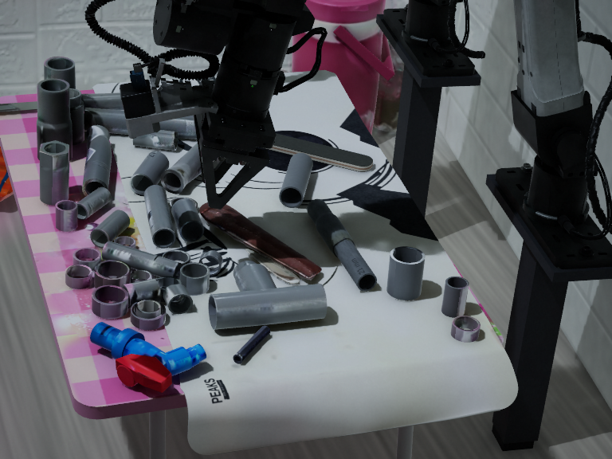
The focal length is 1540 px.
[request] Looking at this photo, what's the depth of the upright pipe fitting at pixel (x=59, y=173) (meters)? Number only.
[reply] 1.61
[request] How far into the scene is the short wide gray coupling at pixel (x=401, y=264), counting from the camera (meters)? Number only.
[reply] 1.50
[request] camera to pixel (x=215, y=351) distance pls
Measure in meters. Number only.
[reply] 1.43
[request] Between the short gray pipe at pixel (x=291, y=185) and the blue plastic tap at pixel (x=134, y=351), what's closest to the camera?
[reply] blue plastic tap
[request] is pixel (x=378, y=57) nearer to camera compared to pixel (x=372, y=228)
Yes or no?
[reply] no
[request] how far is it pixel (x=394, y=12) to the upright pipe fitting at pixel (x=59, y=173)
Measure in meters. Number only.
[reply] 0.67
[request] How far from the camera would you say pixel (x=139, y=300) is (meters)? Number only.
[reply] 1.47
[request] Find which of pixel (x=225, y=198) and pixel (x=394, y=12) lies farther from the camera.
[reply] pixel (x=394, y=12)
